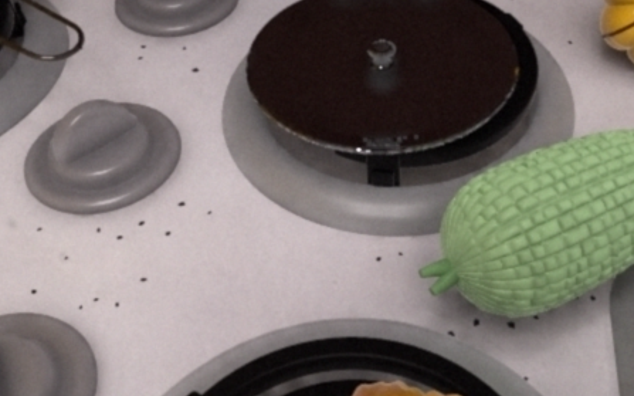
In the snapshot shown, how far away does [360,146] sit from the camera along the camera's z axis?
218 mm

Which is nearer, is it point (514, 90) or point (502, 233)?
point (502, 233)

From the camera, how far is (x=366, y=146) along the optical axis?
0.715 ft

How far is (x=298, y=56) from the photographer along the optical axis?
0.255m

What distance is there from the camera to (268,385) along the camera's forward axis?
176 mm

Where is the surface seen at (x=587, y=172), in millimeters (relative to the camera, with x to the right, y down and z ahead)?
(71, -7, 180)

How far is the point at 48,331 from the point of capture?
21.0cm

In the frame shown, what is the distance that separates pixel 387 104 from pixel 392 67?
0.019 m

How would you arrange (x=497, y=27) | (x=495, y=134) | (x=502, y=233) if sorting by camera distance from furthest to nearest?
(x=497, y=27) > (x=495, y=134) > (x=502, y=233)

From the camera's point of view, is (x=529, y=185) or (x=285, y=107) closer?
(x=529, y=185)

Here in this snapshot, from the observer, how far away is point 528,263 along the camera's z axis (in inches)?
6.78

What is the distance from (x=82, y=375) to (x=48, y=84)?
0.436 ft

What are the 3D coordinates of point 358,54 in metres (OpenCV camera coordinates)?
(0.015, -0.050, 0.253)

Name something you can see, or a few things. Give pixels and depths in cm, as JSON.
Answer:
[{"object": "knob", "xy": [102, 141], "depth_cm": 25.2}, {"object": "dark pot lid", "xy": [355, 48], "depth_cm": 25.6}]

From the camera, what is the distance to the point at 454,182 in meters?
0.226

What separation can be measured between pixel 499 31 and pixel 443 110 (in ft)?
0.144

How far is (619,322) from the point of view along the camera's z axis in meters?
0.194

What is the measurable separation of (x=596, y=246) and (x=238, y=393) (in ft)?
0.317
